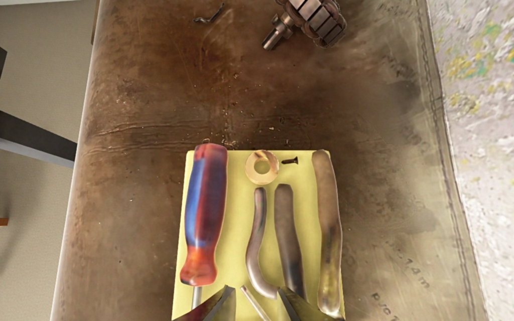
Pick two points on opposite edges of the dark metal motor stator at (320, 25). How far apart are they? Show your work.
Real size ≈ 9.1 cm
Edges: (273, 25), (346, 25)
Size in the image = 346 − 273 = 73 px
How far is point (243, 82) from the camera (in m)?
0.299
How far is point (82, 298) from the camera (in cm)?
22.5
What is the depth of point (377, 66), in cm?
29.2
